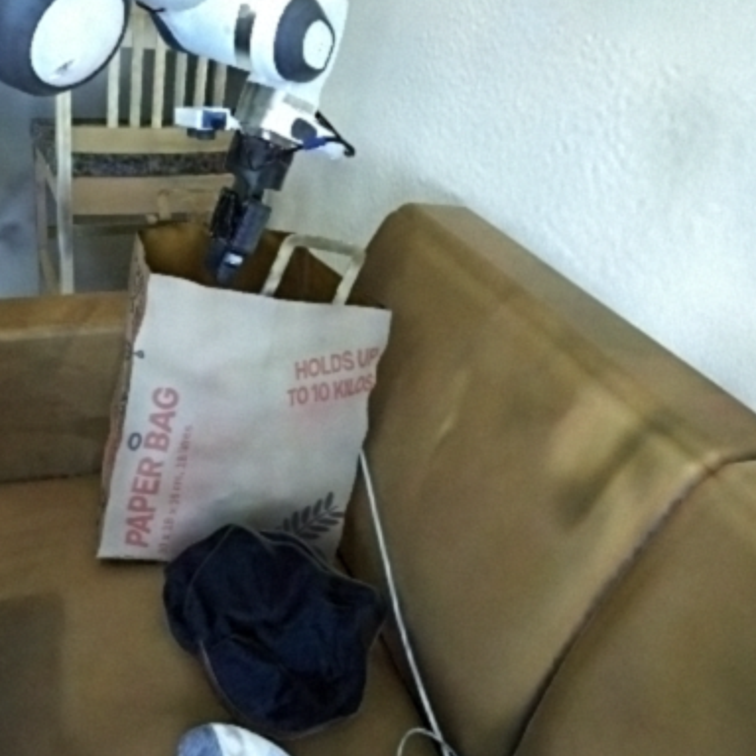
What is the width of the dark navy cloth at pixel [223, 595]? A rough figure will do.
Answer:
0.24m
